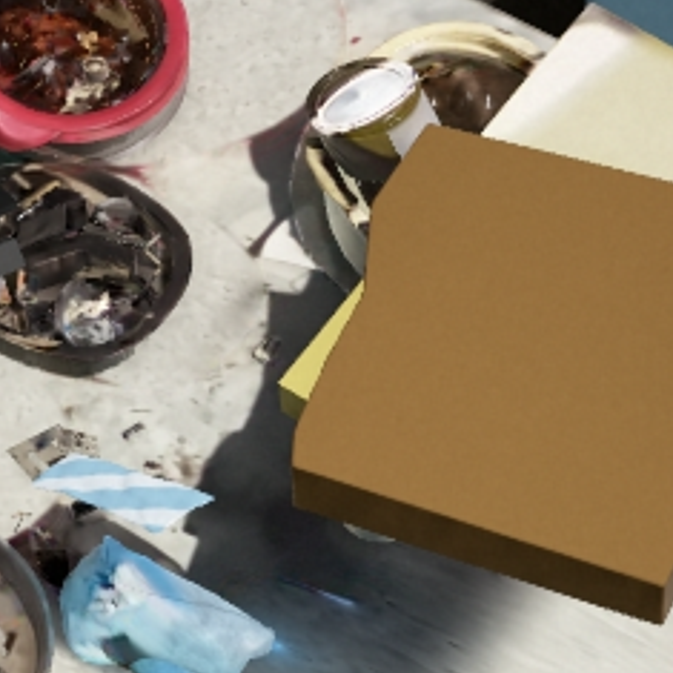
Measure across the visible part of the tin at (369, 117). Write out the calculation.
Physical span ≈ 8.4 cm
Endpoints: (326, 145), (420, 86)
Span in the image = √((420 - 326)² + (145 - 86)²) = 111 px
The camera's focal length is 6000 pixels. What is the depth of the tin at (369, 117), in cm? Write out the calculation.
Distance from the camera = focal length · physical span / span in the image = 6000 · 8.4 / 111 = 454.1 cm
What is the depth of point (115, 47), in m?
4.722
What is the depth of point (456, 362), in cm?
437.2
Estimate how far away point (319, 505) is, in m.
4.376
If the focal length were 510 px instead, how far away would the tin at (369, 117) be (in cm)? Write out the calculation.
Distance from the camera = focal length · physical span / span in the image = 510 · 8.4 / 111 = 38.6 cm
